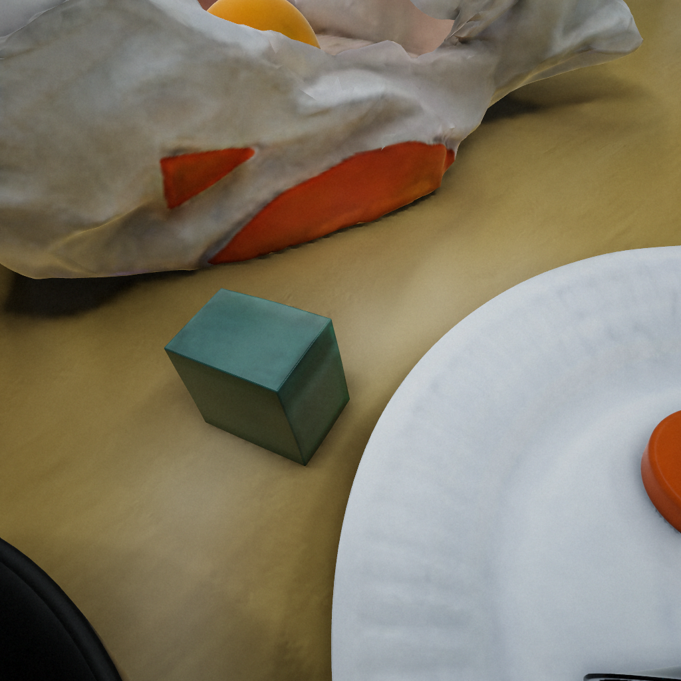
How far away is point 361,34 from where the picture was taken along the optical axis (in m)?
0.40

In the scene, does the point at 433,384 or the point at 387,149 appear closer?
the point at 433,384

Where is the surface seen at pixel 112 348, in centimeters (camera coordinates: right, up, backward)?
(-8.9, -0.3, -20.2)

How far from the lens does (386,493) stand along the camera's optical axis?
126 mm

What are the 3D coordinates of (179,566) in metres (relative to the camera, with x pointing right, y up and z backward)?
(-0.043, -0.061, -0.139)

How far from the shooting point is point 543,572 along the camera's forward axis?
0.404 feet

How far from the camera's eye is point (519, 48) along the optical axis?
0.817 feet

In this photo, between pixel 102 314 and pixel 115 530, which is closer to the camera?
pixel 115 530

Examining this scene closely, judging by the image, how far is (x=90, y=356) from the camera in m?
0.20

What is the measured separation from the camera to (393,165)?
221mm

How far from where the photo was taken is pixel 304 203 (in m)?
0.22

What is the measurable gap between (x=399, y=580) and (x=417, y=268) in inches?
5.04

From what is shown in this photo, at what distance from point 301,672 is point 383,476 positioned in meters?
0.05

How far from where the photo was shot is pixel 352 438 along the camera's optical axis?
6.27 inches

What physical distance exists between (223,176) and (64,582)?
0.15 m

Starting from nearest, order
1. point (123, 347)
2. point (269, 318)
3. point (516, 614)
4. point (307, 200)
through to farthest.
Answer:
point (516, 614)
point (269, 318)
point (123, 347)
point (307, 200)

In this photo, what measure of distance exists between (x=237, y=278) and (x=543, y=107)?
203mm
